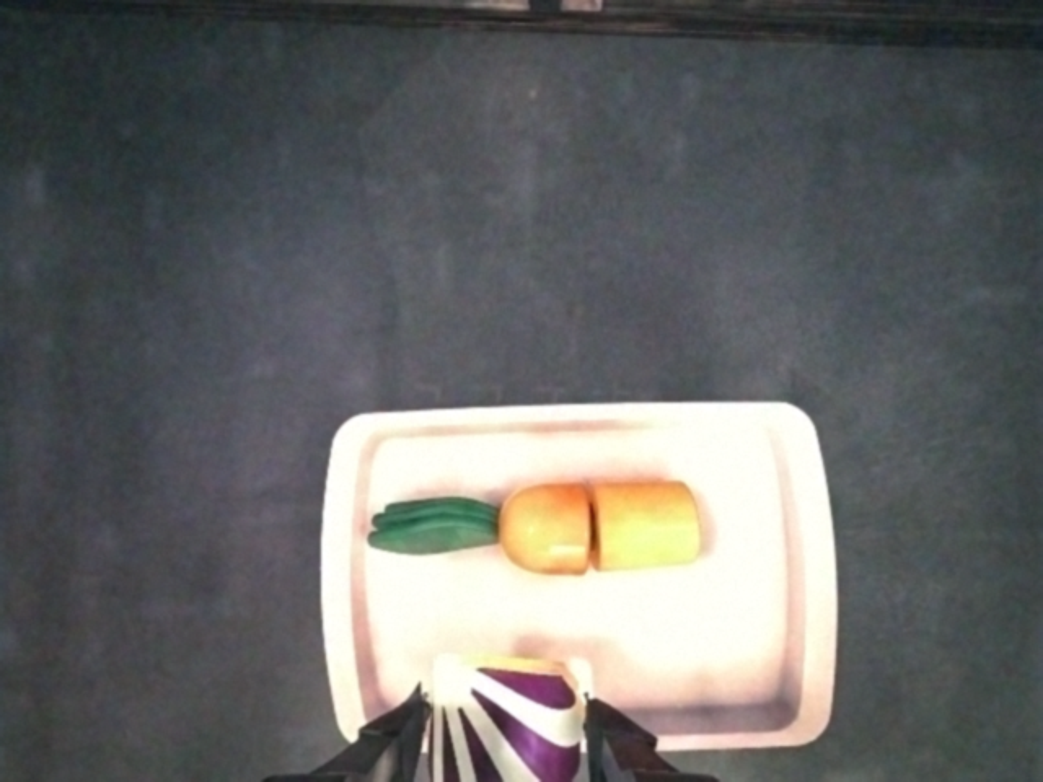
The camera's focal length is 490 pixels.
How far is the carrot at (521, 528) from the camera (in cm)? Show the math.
Actual size ≈ 12.8 cm
Opposite edges: (376, 528), (700, 528)
Size in pixels = 700 - 376 = 324 px
Depth = focal length · actual size / size in pixels = 490 · 12.8 / 324 = 19.4 cm
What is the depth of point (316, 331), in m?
0.343
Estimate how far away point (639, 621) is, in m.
0.222
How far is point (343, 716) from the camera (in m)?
0.214
